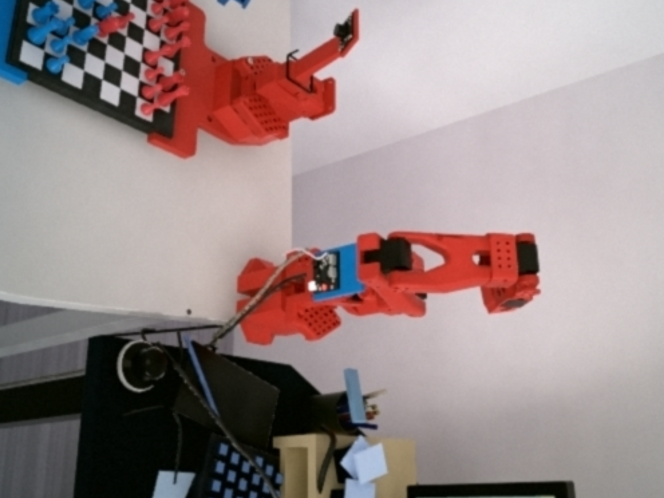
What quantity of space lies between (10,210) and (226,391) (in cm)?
31.1

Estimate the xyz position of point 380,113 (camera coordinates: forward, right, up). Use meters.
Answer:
(1.574, 0.107, 0.296)

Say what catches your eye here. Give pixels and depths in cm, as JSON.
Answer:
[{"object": "tablet", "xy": [257, 407], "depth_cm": 87.7}, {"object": "paper", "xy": [169, 490], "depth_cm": 76.3}]

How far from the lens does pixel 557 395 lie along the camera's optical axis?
1.328m

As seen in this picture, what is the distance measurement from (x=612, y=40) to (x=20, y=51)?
103.7 cm

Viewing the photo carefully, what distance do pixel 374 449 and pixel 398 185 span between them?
0.902 metres

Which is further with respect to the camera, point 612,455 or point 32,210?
point 612,455

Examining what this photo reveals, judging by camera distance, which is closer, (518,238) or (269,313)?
(518,238)

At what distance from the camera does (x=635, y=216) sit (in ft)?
4.302

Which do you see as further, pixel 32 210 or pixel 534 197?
pixel 534 197

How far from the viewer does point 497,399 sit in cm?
140.1

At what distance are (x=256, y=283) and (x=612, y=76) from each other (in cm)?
91.8

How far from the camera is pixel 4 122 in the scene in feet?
2.257

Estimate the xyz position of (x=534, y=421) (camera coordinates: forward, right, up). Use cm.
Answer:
(134.5, 37.8, -32.0)

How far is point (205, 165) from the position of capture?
0.883 metres

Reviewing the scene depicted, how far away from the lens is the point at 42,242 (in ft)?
2.277

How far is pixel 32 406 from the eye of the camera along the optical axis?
841 mm

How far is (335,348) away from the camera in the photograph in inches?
66.01
